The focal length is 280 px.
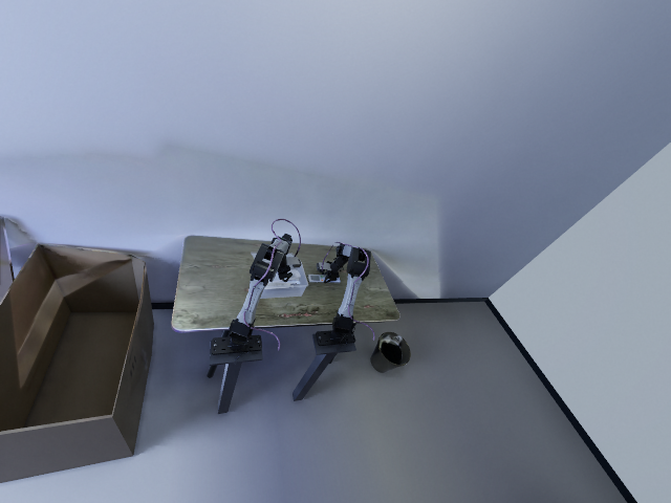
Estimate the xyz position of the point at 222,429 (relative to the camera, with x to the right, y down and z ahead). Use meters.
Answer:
(-0.646, 1.019, 1.611)

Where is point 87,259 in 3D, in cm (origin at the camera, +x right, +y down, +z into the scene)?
(-131.7, 4.2, 149.3)

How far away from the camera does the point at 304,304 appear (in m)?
1.502

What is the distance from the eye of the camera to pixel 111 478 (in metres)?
1.331

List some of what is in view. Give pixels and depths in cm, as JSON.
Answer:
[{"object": "waste bin", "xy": [386, 349], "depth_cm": 213.3}]

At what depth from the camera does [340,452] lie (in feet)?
5.682

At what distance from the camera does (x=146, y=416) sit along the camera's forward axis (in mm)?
1533

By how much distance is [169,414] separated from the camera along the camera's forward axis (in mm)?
1574

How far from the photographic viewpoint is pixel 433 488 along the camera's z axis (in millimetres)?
1767

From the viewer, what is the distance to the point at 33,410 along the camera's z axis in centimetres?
139.2

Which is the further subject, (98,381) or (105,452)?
(98,381)

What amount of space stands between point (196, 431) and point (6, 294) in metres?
1.087

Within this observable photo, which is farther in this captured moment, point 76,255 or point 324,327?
point 324,327

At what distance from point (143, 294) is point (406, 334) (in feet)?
6.765

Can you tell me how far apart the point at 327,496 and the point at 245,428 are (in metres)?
0.588

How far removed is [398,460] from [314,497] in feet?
1.950

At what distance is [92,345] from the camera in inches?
65.75

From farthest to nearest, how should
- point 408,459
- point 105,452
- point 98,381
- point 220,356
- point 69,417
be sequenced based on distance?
point 408,459 > point 98,381 > point 69,417 > point 105,452 > point 220,356
